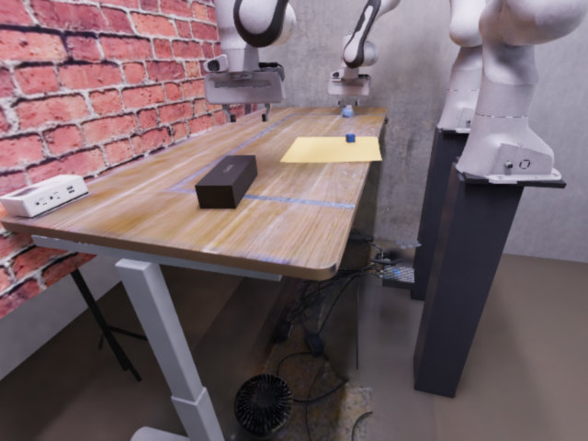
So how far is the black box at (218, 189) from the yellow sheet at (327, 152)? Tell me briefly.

Looks like 46.3 centimeters.

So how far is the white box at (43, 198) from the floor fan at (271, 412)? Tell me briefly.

Looks like 91.8 centimeters.

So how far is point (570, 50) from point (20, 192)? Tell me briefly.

Looks like 208.8 centimeters.

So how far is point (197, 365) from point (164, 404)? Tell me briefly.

Looks like 17.9 centimeters.

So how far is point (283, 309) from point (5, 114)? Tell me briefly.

Looks like 125.2 centimeters.

